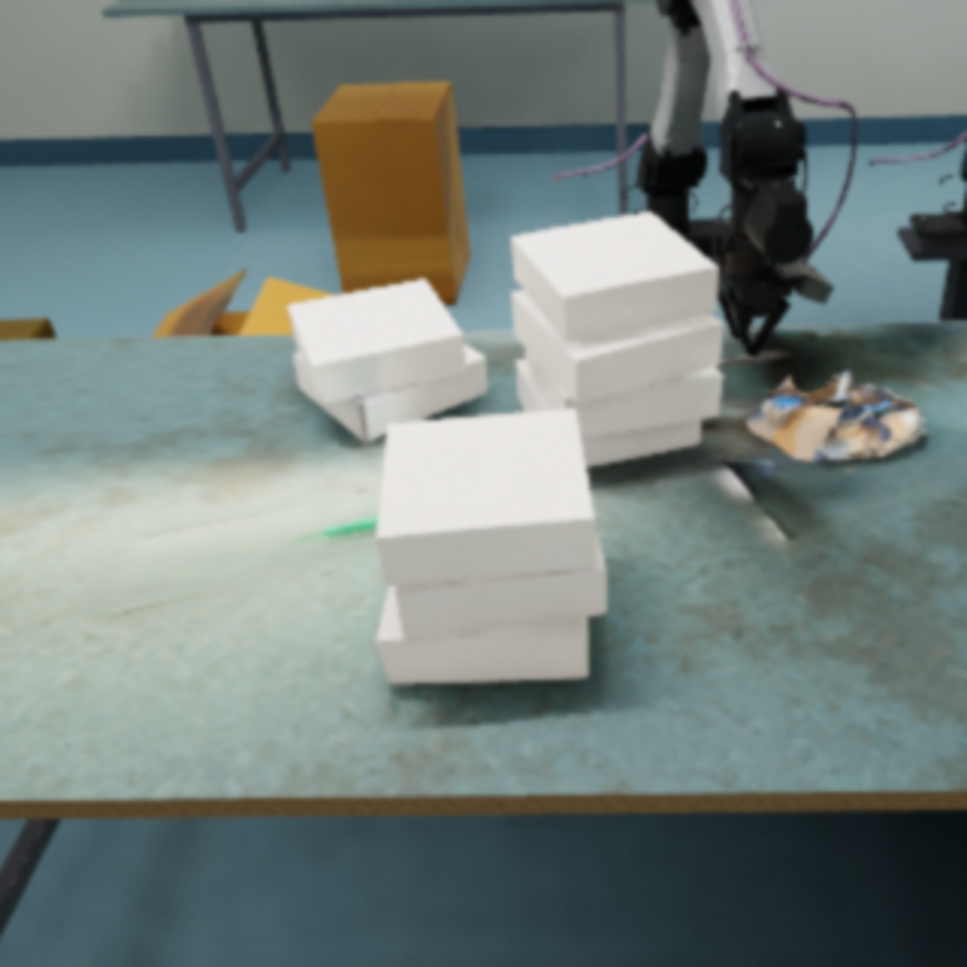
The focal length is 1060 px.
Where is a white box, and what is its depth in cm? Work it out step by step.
Location: (466, 605)
Endpoints: (402, 627), (607, 571)
Size in pixels = √((607 - 402)² + (627 - 571)²) = 213 px
Actual size ≈ 16.8 cm
Distance from the camera = focal length · actual size / size in pixels = 1060 · 16.8 / 213 = 83.6 cm
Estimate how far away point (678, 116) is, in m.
1.382
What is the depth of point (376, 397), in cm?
117.3
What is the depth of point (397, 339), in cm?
117.0
